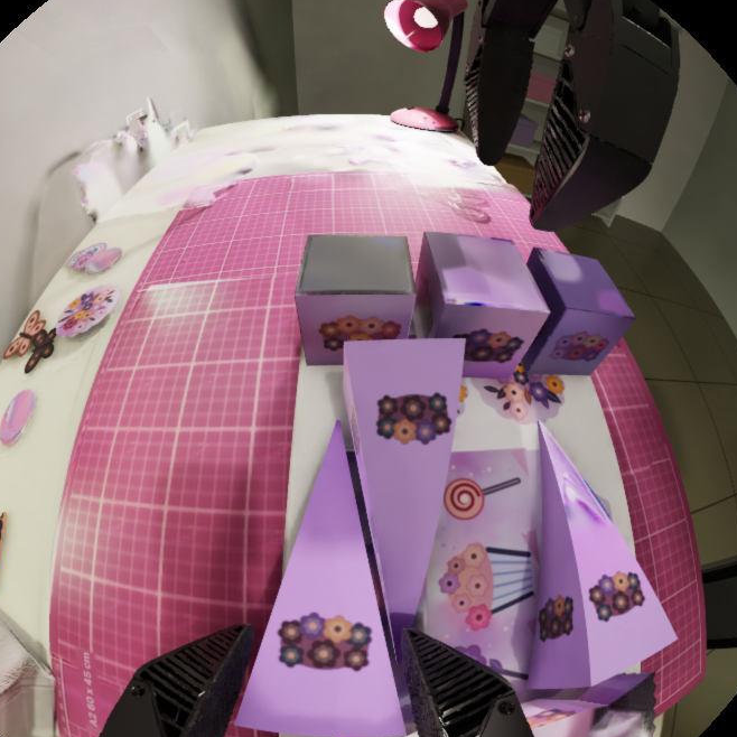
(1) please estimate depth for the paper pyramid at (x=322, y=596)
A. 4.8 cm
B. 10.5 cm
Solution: B
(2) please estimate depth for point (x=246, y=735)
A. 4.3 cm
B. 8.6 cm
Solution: B
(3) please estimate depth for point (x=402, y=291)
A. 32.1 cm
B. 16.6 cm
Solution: B
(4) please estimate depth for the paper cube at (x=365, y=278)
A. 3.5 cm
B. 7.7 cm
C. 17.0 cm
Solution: C
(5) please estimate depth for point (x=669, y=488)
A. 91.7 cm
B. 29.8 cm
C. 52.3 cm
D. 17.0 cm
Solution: D
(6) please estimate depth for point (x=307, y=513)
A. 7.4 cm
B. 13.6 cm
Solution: B
